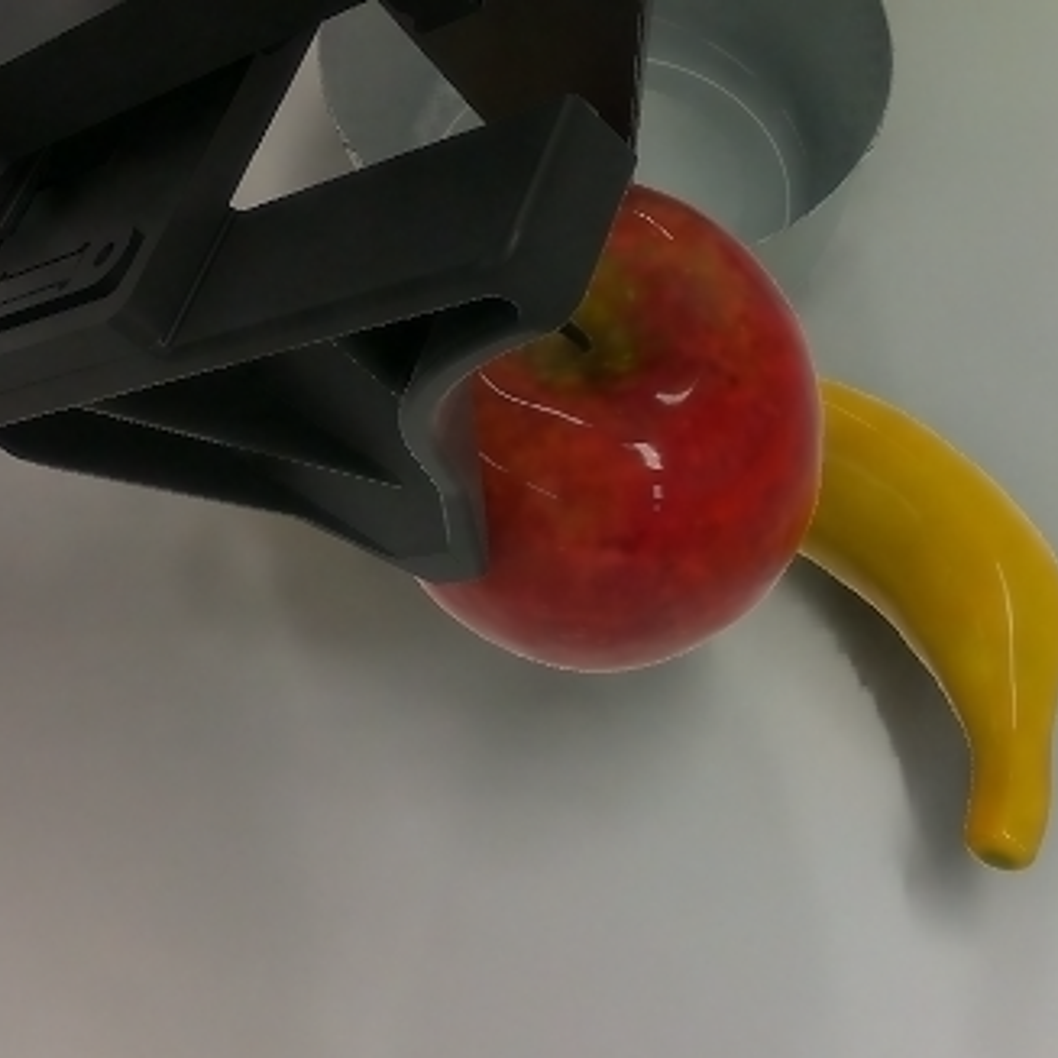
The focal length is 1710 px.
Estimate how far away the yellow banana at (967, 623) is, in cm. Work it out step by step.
True span ≈ 8.7 cm
Endpoints: (830, 381), (1051, 772)
Span in pixels = √((1051 - 830)² + (772 - 381)²) = 449 px
Distance = focal length × true span / span in pixels = 1710 × 8.7 / 449 = 33.1 cm
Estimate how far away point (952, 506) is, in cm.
32.3
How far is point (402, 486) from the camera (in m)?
0.237
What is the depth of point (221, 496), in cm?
23.8
